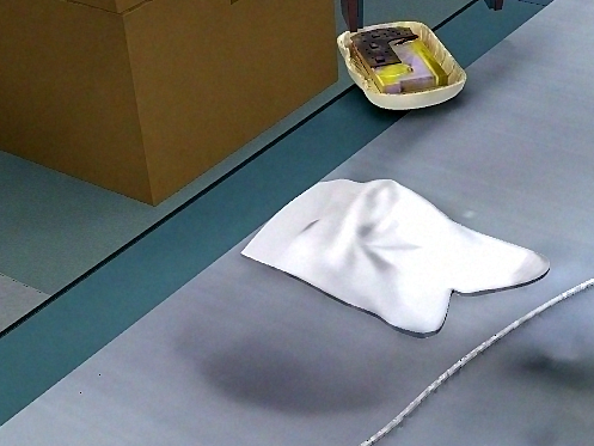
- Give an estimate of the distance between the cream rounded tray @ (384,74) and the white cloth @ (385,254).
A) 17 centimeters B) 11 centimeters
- A
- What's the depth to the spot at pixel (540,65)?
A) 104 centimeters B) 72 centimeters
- B
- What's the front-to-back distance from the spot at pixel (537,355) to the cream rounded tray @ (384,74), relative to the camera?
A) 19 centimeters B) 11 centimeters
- A
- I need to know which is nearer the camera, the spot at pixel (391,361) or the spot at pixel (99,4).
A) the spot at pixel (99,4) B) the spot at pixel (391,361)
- B
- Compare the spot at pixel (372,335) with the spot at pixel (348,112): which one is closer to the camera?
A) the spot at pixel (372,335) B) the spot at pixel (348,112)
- A
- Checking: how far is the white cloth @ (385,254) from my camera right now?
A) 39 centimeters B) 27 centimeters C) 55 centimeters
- C
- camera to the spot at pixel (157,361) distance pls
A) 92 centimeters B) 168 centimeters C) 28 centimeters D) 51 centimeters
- D
